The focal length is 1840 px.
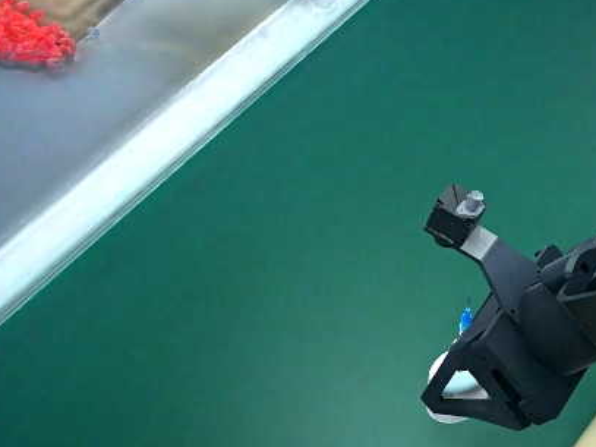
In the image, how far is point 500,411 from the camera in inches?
42.76

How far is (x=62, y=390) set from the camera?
1.247 meters

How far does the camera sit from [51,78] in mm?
1516

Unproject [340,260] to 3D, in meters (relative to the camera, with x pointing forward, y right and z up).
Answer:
(1.357, 0.031, -0.027)

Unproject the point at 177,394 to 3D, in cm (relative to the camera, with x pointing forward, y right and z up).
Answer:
(124.6, -8.1, -11.6)

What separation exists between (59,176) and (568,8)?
0.495 meters

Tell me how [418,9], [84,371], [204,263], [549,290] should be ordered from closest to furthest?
[549,290] → [84,371] → [204,263] → [418,9]

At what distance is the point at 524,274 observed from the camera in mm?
1087

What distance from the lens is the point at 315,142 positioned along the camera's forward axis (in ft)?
4.811

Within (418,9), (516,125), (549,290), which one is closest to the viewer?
(549,290)

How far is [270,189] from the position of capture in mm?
1419

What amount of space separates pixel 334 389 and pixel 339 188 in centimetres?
22.0

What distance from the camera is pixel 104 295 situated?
4.337 feet

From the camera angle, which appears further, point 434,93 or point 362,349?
point 434,93

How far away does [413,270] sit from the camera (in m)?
1.350

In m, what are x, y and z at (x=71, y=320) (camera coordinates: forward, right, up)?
(1.301, -0.160, -0.068)

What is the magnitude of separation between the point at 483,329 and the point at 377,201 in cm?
34.8

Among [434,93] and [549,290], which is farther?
[434,93]

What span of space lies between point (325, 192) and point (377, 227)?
56 mm

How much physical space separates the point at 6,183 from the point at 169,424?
0.280 metres

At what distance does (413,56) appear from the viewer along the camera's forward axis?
1.563m

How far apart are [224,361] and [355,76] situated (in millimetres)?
357

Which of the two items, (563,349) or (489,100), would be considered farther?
(489,100)
